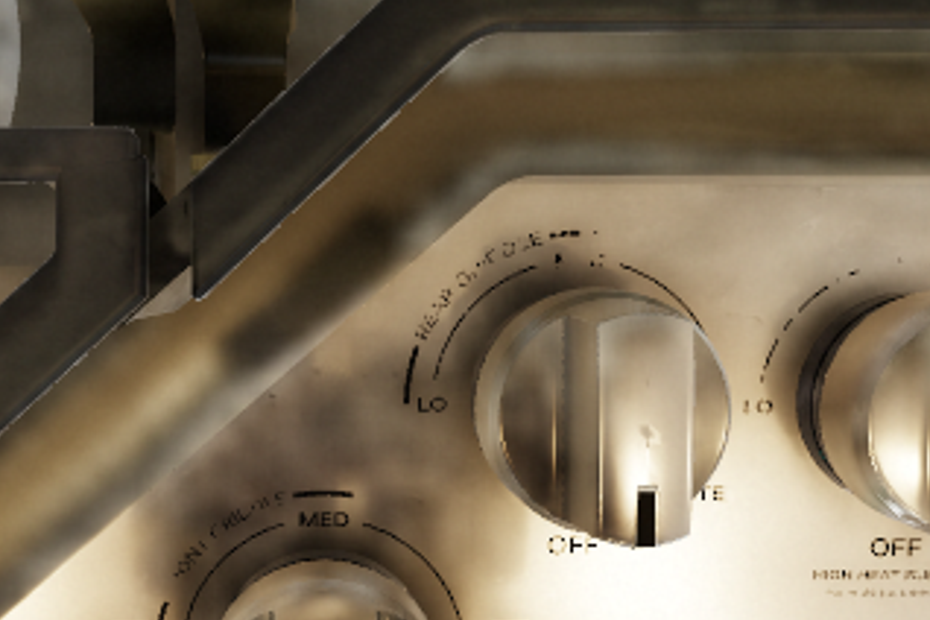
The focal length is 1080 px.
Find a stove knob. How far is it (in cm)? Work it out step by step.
Pixel: (656, 416)
Edge pixels: (480, 370), (724, 452)
Apparent size = √((724 - 480)² + (452 - 370)²) = 257 px
True size ≈ 4.3 cm
Depth = focal length × true size / apparent size = 1080 × 4.3 / 257 = 18.1 cm
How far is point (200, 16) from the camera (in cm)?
18.4
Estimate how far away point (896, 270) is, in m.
0.20
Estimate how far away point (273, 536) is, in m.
0.21
